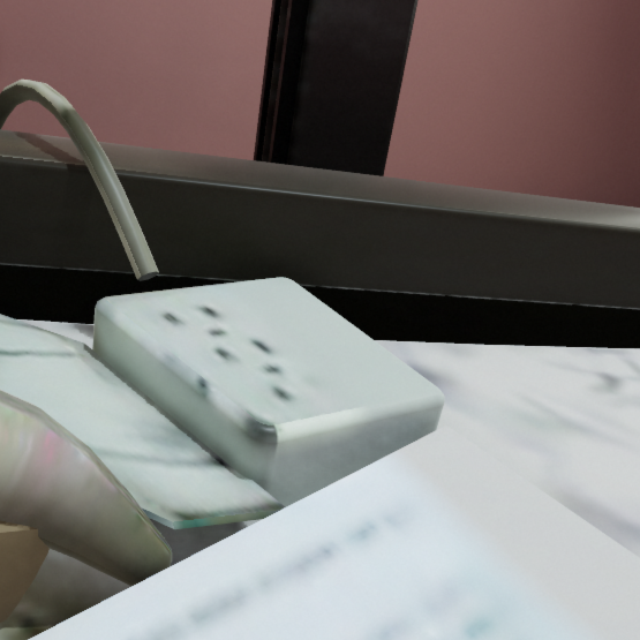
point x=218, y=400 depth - 0.171 m
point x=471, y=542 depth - 0.148 m
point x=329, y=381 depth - 0.189 m
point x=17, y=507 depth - 0.123 m
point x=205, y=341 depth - 0.194 m
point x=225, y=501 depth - 0.156 m
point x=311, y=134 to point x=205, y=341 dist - 0.514 m
